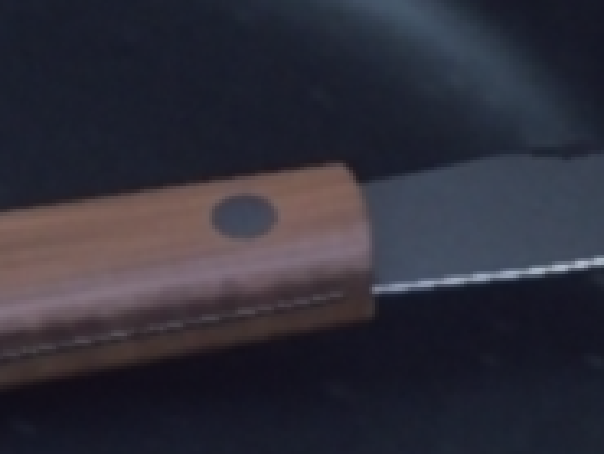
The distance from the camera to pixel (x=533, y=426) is 12.5 inches.
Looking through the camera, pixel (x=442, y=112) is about 13.8 inches away.
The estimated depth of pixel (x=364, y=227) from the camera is 12.1 inches.
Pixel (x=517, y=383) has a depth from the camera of 12.7 inches.
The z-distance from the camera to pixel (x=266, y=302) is 12.0 inches.
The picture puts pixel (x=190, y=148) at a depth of 13.6 inches.
